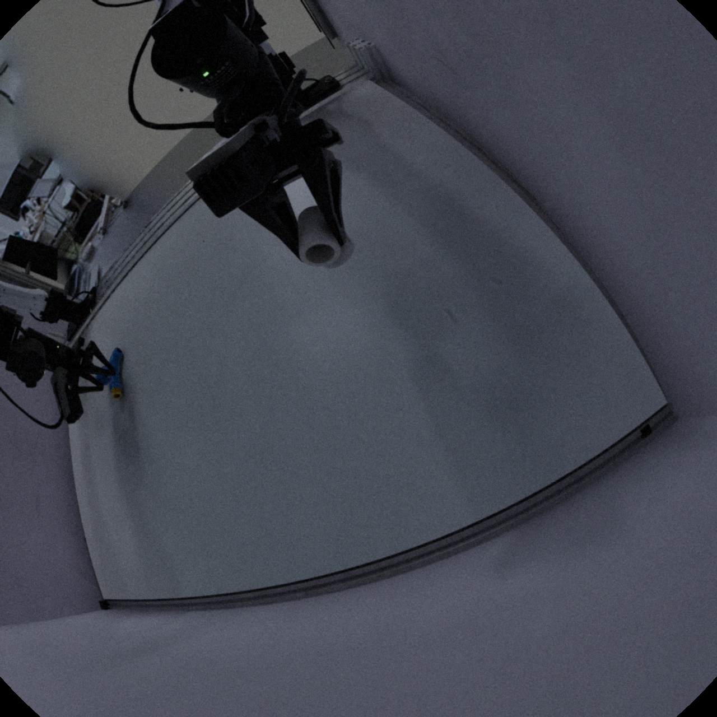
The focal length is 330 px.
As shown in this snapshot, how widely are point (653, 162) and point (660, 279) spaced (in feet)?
0.328

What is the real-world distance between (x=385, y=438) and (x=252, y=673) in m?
0.249

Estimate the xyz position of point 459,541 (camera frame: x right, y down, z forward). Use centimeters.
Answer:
(10.1, 18.2, 28.3)

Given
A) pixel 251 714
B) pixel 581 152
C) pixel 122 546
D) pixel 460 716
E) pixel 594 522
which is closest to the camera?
pixel 460 716

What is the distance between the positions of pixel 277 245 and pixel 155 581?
0.616 meters

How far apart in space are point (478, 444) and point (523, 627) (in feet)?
0.646

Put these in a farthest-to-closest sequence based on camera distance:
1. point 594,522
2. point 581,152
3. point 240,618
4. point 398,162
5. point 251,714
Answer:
point 398,162 → point 240,618 → point 581,152 → point 594,522 → point 251,714

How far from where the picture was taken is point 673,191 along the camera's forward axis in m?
0.122

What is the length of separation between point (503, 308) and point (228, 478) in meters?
0.391

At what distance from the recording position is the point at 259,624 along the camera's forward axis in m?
0.257

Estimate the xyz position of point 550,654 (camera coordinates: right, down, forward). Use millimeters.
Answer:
(74, 114, 74)

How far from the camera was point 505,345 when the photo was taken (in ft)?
0.994

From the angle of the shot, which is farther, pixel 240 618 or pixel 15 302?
pixel 15 302

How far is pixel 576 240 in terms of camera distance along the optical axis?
0.965 feet

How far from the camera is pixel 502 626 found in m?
0.114

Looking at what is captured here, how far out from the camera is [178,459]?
0.441 metres

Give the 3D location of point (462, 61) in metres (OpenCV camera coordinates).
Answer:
(0.117, -0.335, 0.252)

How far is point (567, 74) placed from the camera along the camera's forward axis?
142 millimetres

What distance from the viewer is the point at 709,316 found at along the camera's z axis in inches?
5.37

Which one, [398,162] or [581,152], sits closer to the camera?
[581,152]

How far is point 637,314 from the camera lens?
0.784 feet

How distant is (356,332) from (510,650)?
32.5 cm

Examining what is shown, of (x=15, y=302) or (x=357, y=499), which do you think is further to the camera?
(x=15, y=302)
